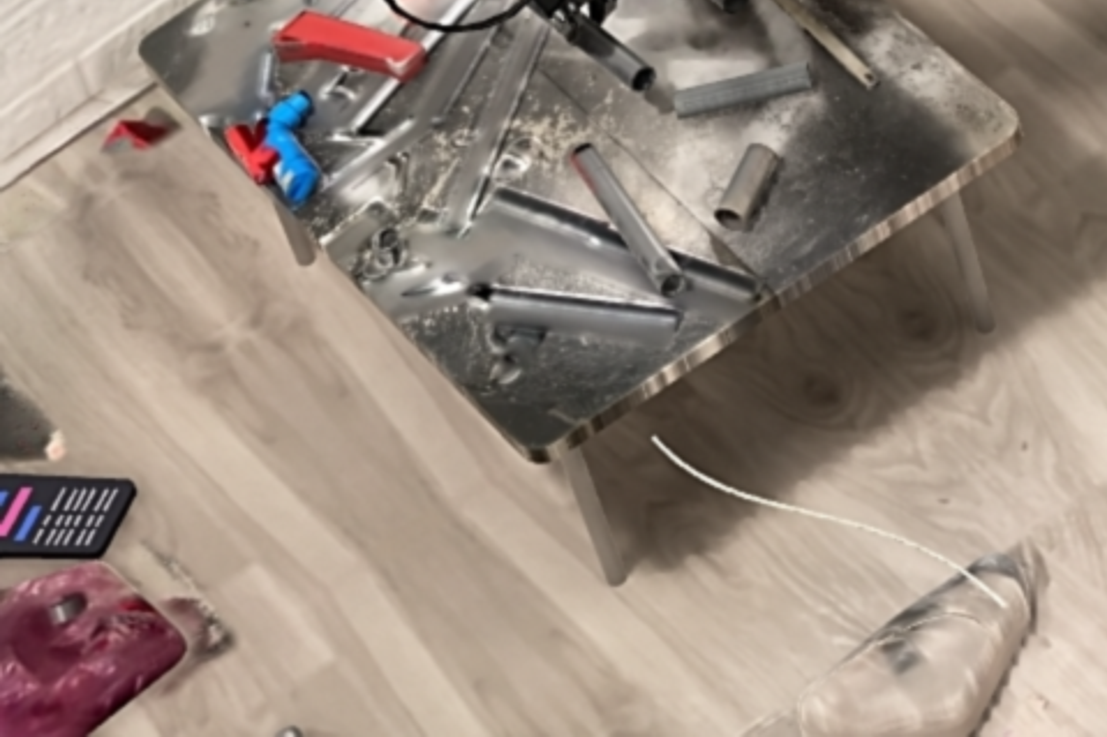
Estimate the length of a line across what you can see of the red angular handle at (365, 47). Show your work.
Real size ≈ 12.6 cm
Edges: (275, 32), (429, 59)
Size in the image = sqrt((429 - 275)^2 + (59 - 32)^2) = 156 px
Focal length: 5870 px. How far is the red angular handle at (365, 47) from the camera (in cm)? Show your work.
Distance from the camera = focal length * real size / size in the image = 5870 * 12.6 / 156 = 474.1 cm
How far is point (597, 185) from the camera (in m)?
4.302
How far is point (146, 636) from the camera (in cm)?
442.4
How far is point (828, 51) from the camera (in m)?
4.371
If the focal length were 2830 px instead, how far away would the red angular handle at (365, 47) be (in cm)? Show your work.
Distance from the camera = focal length * real size / size in the image = 2830 * 12.6 / 156 = 228.6 cm
